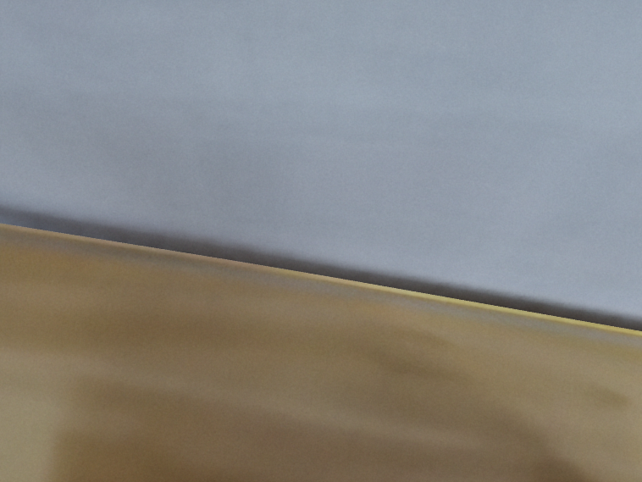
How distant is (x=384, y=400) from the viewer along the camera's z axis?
45.0 cm

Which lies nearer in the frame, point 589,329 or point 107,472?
point 107,472

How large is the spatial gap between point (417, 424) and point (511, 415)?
55 mm

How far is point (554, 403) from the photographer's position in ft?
1.481

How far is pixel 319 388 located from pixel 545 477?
0.449ft

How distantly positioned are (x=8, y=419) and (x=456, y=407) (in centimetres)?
25.6

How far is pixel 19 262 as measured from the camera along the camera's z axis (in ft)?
1.544

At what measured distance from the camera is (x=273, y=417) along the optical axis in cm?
44.6

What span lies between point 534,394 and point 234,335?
0.179 metres

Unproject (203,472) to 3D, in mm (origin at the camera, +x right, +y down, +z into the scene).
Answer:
(-66, 130, 436)

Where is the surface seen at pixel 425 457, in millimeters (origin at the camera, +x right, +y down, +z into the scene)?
(59, 123, 441)

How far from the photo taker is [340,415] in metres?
0.447

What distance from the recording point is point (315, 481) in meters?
0.436

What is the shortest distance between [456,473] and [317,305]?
0.125m

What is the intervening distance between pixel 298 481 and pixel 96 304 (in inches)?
6.22

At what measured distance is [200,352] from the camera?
45.6 cm

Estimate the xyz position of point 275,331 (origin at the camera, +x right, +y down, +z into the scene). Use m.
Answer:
(-0.027, 0.054, 0.461)

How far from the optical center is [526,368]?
45.7cm

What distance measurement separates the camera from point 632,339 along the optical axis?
0.464m
